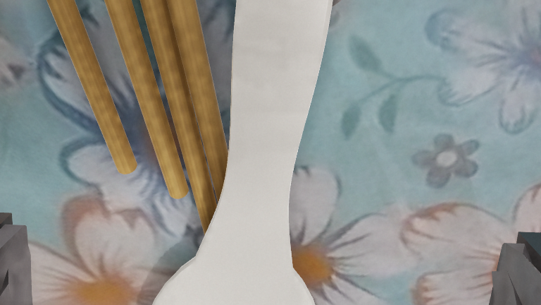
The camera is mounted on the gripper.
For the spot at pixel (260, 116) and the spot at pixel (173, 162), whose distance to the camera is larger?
The spot at pixel (173, 162) is the more distant one.
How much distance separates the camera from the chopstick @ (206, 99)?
Around 16.2 cm.
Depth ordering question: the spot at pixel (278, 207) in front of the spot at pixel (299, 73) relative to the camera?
no
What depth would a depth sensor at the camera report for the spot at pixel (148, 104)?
16.3 cm from the camera.
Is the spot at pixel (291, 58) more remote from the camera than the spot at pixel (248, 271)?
no
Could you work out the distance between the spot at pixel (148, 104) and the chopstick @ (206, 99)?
Somewhere around 1.5 cm.
